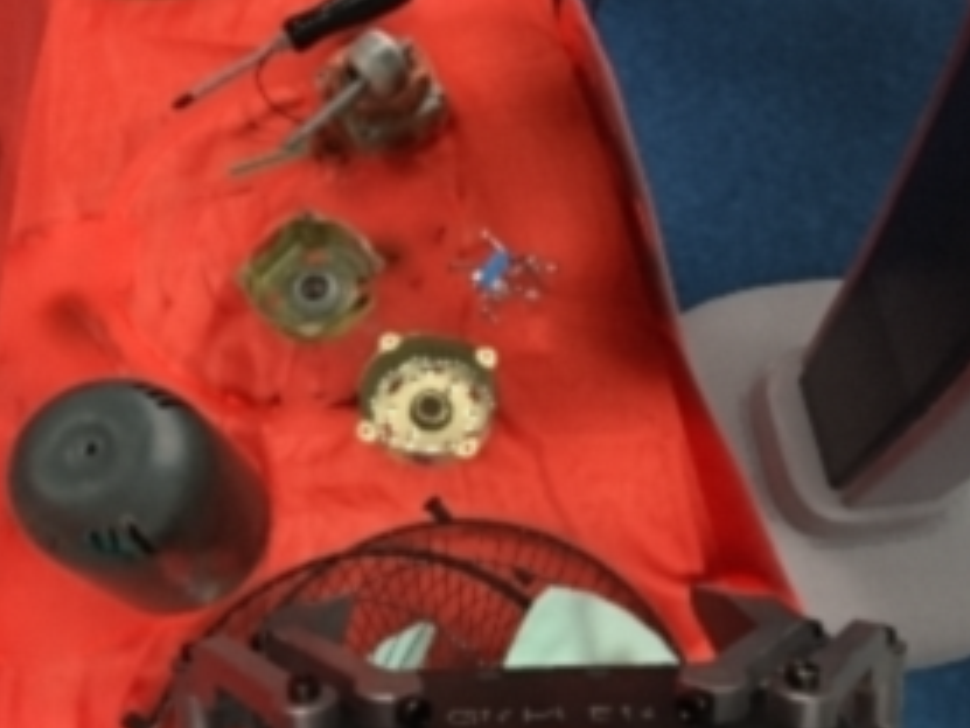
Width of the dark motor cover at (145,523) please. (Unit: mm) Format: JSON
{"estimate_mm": 96}
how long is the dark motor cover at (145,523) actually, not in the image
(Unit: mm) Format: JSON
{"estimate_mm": 142}
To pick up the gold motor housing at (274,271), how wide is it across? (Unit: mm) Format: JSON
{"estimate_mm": 88}
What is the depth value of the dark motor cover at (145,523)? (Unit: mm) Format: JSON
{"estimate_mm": 347}
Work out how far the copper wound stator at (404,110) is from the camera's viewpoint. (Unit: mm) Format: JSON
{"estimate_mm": 506}
